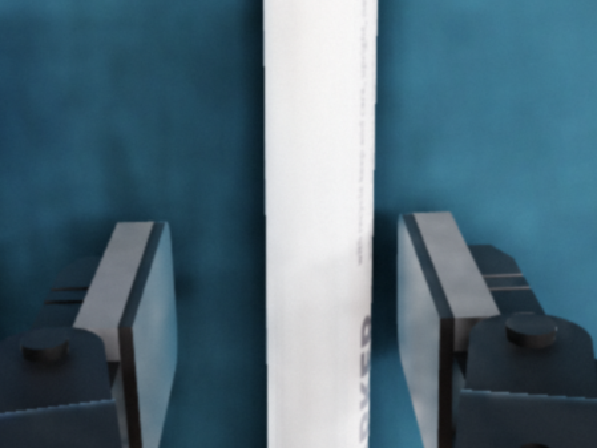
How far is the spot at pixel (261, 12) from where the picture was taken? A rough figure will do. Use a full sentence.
Seen from the camera, the spot at pixel (261, 12) lies at a depth of 15 centimetres.
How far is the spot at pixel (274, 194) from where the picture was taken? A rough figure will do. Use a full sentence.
Seen from the camera, the spot at pixel (274, 194) lies at a depth of 15 centimetres.
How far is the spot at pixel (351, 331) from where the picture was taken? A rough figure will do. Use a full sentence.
Seen from the camera, the spot at pixel (351, 331) lies at a depth of 15 centimetres.
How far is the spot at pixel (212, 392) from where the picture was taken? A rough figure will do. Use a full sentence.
Seen from the camera, the spot at pixel (212, 392) lies at a depth of 17 centimetres.
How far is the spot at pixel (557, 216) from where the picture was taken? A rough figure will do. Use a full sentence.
Seen from the camera, the spot at pixel (557, 216) lies at a depth of 16 centimetres.
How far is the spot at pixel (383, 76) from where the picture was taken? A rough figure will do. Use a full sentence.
Seen from the camera, the spot at pixel (383, 76) lies at a depth of 16 centimetres.
